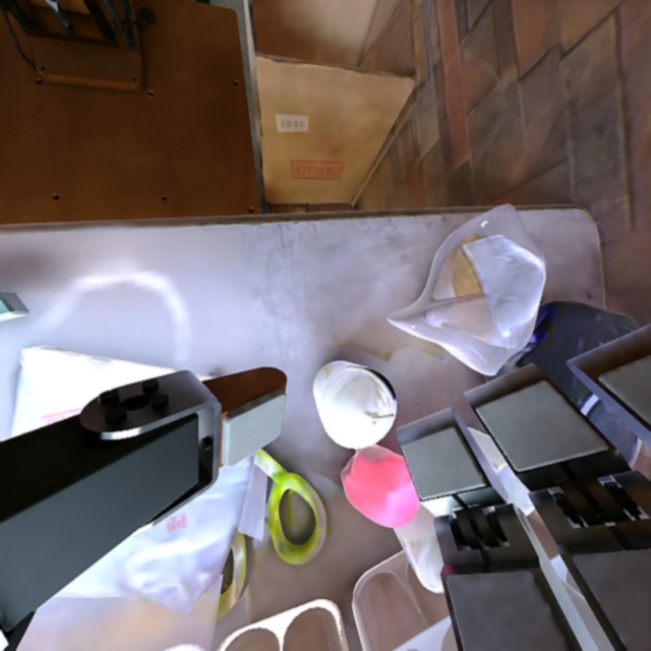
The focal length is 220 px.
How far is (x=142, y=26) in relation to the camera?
455 mm

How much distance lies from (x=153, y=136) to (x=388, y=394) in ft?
2.25

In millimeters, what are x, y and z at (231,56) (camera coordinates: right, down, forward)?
(-214, -613, 495)

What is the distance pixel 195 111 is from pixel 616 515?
76.9 cm

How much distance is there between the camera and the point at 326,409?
10.0 centimetres

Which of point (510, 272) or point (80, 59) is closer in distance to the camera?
point (510, 272)

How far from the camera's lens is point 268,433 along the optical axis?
84mm

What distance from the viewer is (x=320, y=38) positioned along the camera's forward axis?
1.494ft

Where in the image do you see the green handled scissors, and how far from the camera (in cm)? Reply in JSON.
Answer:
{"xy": [286, 549], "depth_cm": 12.5}

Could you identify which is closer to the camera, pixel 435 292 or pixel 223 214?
pixel 435 292

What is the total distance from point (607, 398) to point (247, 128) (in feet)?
2.30

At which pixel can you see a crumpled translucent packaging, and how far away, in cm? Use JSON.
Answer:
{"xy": [504, 283], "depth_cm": 11.9}

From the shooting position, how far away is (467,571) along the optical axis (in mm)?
73

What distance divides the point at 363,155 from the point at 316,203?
0.715 feet

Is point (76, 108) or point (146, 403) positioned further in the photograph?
point (76, 108)

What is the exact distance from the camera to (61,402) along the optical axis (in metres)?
0.10

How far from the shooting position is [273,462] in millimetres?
126

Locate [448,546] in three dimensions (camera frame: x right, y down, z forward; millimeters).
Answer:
(47, 85, 84)

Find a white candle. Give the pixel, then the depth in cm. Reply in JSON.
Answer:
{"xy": [362, 420], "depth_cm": 9.3}

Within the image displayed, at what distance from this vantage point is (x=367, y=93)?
0.35 meters
